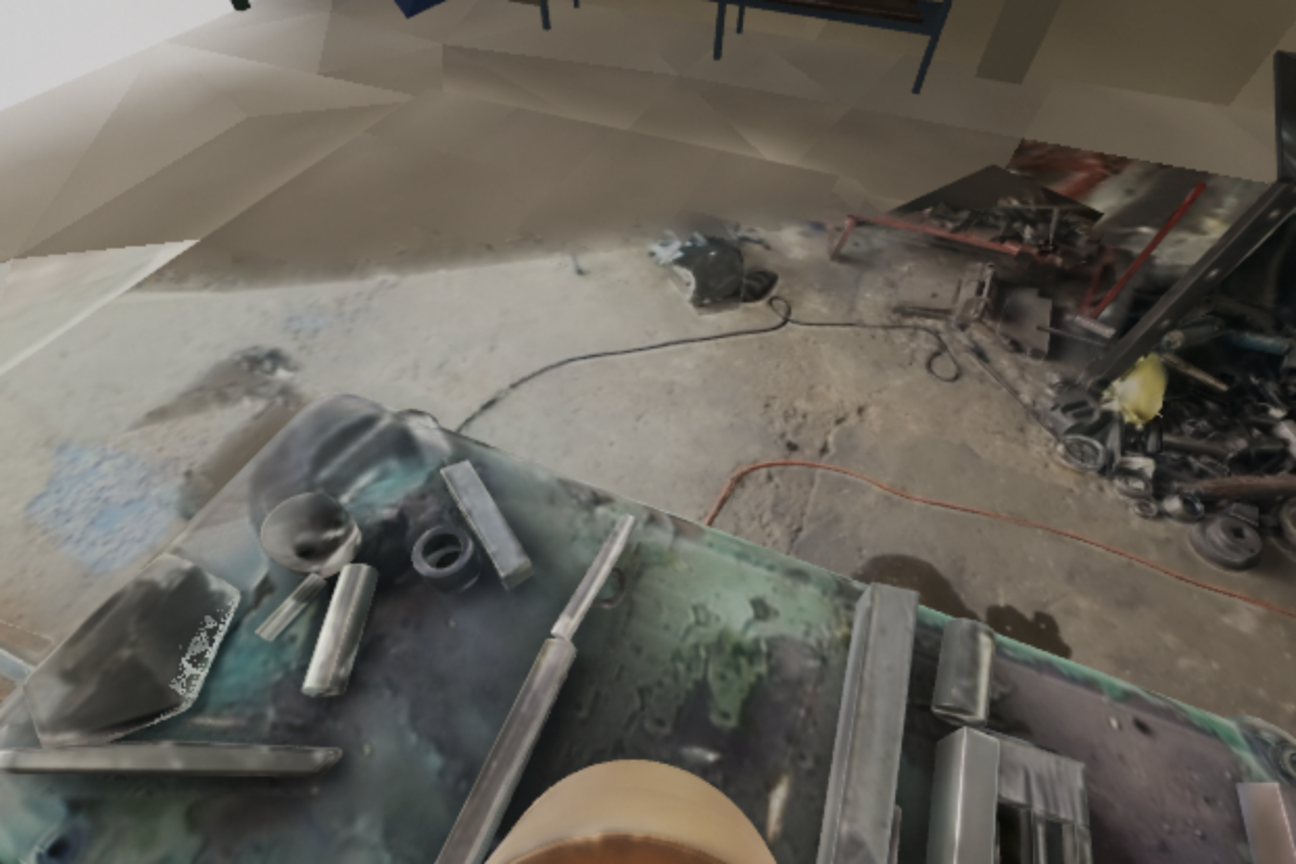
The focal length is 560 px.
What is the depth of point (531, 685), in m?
0.161
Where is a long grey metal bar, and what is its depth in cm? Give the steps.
Pixel: (862, 814)
Edges: (830, 768), (897, 776)
Size in pixels = sqrt((897 - 830)^2 + (776 - 768)^2) = 67 px
Actual size: about 1.7 cm
Depth = focal length * actual size / size in pixels = 560 * 1.7 / 67 = 14.2 cm
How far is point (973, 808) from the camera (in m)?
0.138
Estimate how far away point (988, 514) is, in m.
1.617
